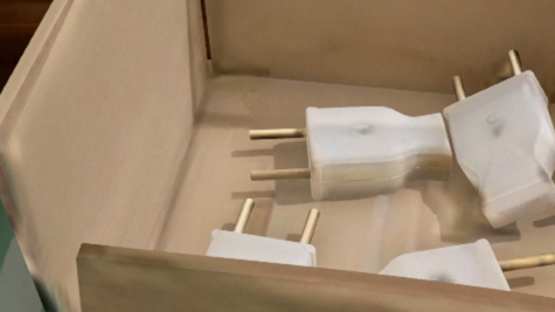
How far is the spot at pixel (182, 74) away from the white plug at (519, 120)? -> 0.102 m
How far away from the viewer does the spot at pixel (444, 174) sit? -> 0.287 m
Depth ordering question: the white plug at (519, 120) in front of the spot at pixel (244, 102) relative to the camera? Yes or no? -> yes
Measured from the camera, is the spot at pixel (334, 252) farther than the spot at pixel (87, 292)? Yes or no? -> yes
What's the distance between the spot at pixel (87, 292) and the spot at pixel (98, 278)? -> 0.006 m
